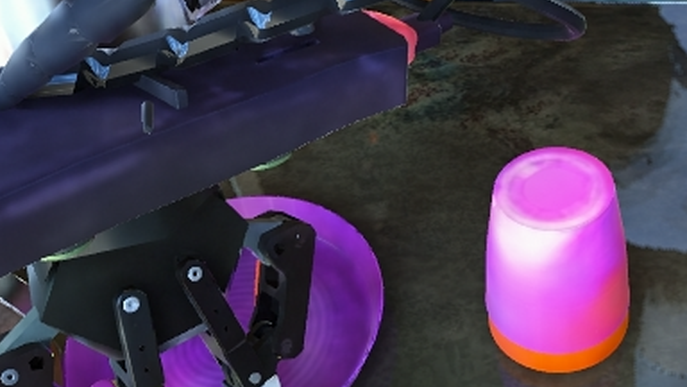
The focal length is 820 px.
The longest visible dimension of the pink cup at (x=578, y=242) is 10.4 centimetres.
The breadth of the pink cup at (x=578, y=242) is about 6.6 centimetres.
